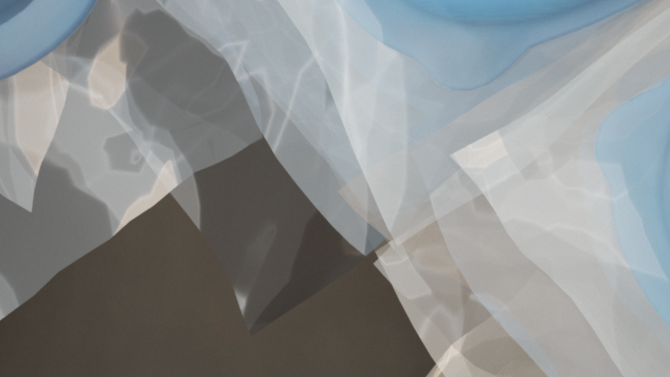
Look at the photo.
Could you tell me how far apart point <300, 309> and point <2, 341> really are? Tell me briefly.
It comes to 10.1 cm.
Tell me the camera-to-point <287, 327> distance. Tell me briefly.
It's about 25.8 cm away.
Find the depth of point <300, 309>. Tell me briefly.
Somewhere near 25.7 cm.
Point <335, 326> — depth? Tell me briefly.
25.7 cm from the camera.
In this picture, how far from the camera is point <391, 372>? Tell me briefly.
Approximately 25.7 cm.
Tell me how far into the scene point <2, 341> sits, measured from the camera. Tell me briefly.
Depth: 26.3 cm.
